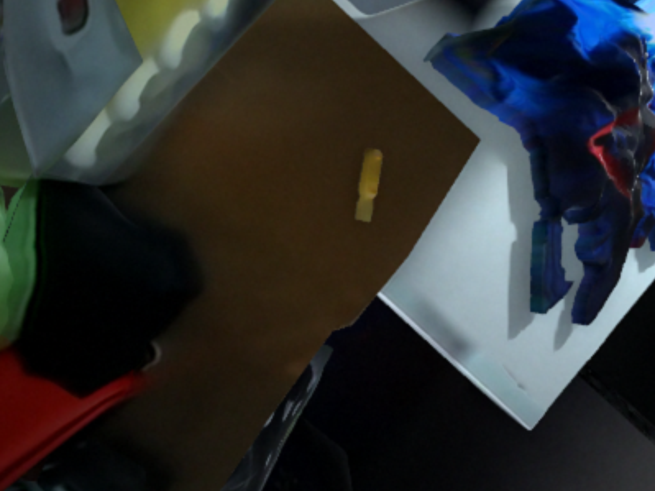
depth to the point at (613, 219) = 31.6 cm
nearer of the point at (293, 465) and the brown cardboard sheet @ (192, 419) = The brown cardboard sheet @ (192, 419)
the blue garment @ (573, 71) depth value = 30.8 cm
the point at (409, 247) z-depth = 33.8 cm
depth to the point at (91, 161) = 30.9 cm
the point at (383, 64) camera depth = 33.9 cm
